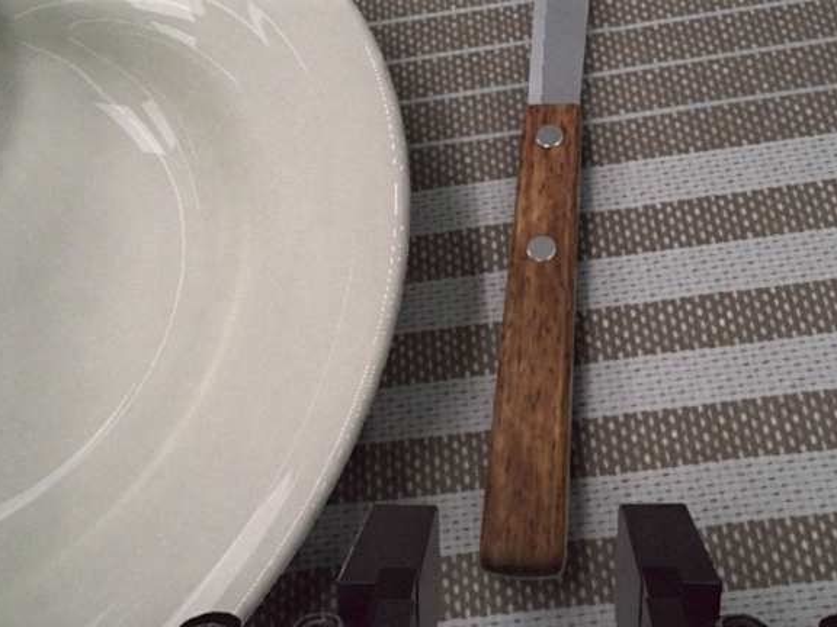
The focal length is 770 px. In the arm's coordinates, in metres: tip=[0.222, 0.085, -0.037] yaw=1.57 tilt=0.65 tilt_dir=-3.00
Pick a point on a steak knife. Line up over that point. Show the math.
Steak knife: pixel (544, 235)
Going straight down, the gripper lands at: (547, 568)
Offset right in the image ≈ 0.000 m
Offset up in the image ≈ 0.064 m
Image right, in the arm's axes = (cos(yaw), sin(yaw)) = (cos(1.57), sin(1.57)) = (0.001, 1.000)
Image up, in the arm's axes = (-sin(yaw), cos(yaw)) = (-1.000, 0.001)
Move = offset right * image right + offset up * image up = 0.000 * (0.001, 1.000) + 0.064 * (-1.000, 0.001) = (-0.064, 0.000) m
Goal = tip + move = (0.222, 0.085) + (-0.064, 0.000) = (0.158, 0.085) m
Distance to move = sqrt((-0.064)^2 + 0.000^2) = 0.064 m
Lined up before the move (within 0.02 m)? 0.064 >= 0.02, so no
